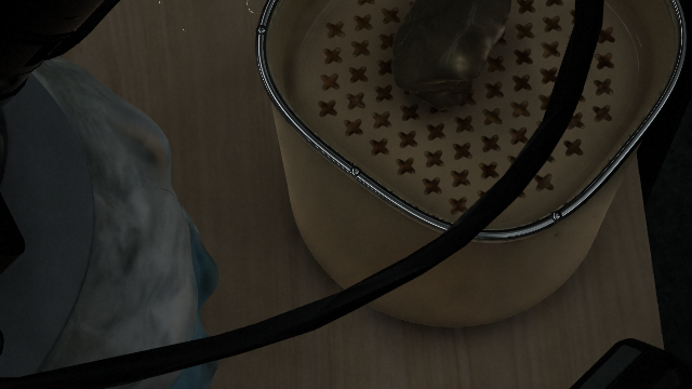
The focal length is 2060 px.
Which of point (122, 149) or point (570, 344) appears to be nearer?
point (122, 149)

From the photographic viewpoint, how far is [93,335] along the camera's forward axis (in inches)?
24.14

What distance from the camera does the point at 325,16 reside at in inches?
31.41

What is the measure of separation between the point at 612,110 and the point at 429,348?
137mm

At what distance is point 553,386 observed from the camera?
85.2 cm

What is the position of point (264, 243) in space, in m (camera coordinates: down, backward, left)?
(0.021, -0.873, 0.035)

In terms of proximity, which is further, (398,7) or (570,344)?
(570,344)

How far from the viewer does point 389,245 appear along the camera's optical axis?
0.785 m

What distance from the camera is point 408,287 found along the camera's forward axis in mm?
818

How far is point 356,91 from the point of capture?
0.785 metres

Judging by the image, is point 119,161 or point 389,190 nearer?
point 119,161

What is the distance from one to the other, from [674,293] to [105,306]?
39.57 inches

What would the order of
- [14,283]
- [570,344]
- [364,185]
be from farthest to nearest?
[570,344] > [364,185] > [14,283]

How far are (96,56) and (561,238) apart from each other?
0.240 m

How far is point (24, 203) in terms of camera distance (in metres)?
0.604

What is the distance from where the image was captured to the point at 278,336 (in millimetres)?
495

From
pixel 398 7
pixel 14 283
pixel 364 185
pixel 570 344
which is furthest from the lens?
pixel 570 344

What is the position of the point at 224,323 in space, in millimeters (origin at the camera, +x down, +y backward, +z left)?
(54, -858, 51)

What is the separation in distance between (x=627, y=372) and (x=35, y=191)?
207mm

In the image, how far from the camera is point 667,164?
1.606 meters

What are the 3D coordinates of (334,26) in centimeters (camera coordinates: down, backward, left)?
(-6.5, -79.7, 0.4)

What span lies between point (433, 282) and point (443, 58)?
103mm

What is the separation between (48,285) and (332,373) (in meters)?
0.269
